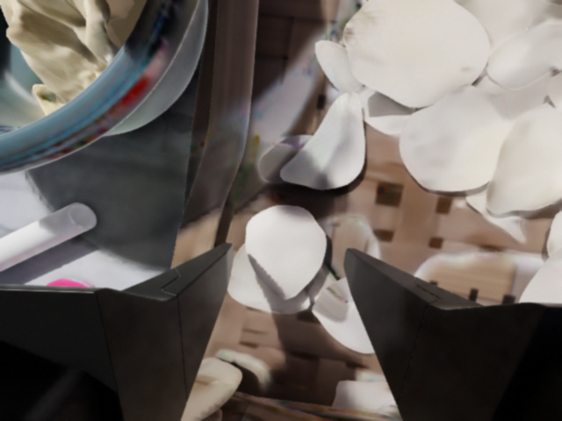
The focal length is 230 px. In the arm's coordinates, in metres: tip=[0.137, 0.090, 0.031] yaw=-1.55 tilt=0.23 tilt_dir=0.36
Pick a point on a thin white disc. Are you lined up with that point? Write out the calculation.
Thin white disc: pixel (297, 259)
Where the gripper would land: (289, 252)
Gap right in the image ~ 0.004 m
Gap up in the image ~ -0.003 m
Image right, in the arm's axes = (cos(yaw), sin(yaw)) = (cos(-1.55), sin(-1.55)) = (0.021, -1.000)
Image up, in the arm's axes = (-sin(yaw), cos(yaw)) = (1.000, 0.021)
Move = gap right * image right + gap up * image up = 0.004 * (0.021, -1.000) + (-0.003) * (1.000, 0.021) = (-0.003, -0.004) m
New position = tip + move = (0.137, 0.090) + (-0.003, -0.004) = (0.134, 0.086) m
Distance to move = sqrt((-0.003)**2 + (-0.004)**2) = 0.005 m
Lined up (within 0.02 m)? 0.005 < 0.02, so yes
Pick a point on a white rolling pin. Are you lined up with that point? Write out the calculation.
White rolling pin: pixel (31, 239)
Where the gripper would land: (289, 252)
Gap right in the image ~ -0.170 m
Gap up in the image ~ -0.008 m (measured in the arm's xy plane; from this camera angle, the point appears above the landing spot)
Image right, in the arm's axes = (cos(yaw), sin(yaw)) = (cos(-1.55), sin(-1.55)) = (0.021, -1.000)
Image up, in the arm's axes = (-sin(yaw), cos(yaw)) = (1.000, 0.021)
Move = gap right * image right + gap up * image up = -0.170 * (0.021, -1.000) + (-0.008) * (1.000, 0.021) = (-0.012, 0.170) m
New position = tip + move = (0.137, 0.090) + (-0.012, 0.170) = (0.125, 0.260) m
Distance to move = sqrt((-0.012)**2 + 0.170**2) = 0.170 m
Lined up (within 0.02 m)? 0.170 >= 0.02, so no
